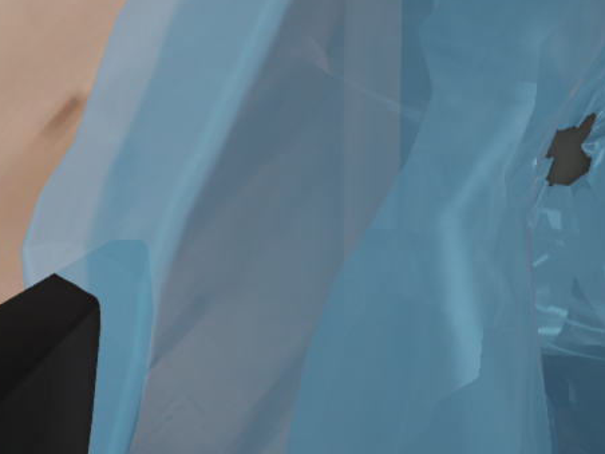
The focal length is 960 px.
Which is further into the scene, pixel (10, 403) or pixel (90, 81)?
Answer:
Pixel (90, 81).
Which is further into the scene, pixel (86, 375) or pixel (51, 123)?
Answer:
Pixel (51, 123).
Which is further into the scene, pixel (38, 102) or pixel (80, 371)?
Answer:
Pixel (38, 102).
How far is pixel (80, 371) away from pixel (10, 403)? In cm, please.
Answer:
Roughly 1.4 cm.
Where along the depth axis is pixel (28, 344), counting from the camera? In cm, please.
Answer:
Roughly 8.1 cm.
